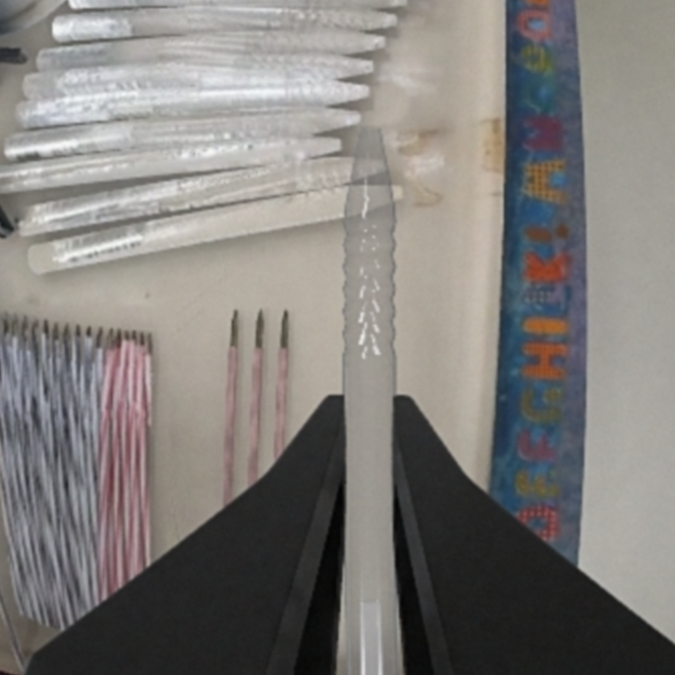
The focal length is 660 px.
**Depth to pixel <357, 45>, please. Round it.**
Maybe 0.20 m.

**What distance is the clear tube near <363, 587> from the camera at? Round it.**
Maybe 0.11 m.

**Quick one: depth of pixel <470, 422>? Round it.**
Approximately 0.19 m.

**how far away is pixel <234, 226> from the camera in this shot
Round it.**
0.20 m.

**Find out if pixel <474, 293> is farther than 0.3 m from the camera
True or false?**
false

